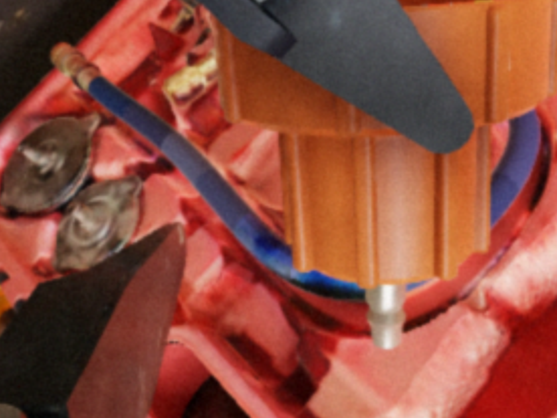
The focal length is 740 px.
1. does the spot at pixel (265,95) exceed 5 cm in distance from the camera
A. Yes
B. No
A.
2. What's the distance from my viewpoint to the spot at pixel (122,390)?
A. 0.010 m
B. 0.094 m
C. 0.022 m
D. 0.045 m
B.
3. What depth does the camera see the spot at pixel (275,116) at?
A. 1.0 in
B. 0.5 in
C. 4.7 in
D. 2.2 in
C.
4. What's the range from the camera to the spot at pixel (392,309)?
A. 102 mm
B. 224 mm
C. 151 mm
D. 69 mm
C.
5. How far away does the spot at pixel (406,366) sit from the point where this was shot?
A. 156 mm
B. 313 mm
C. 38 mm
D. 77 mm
B.
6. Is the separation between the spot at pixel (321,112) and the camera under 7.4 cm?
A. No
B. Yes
A.
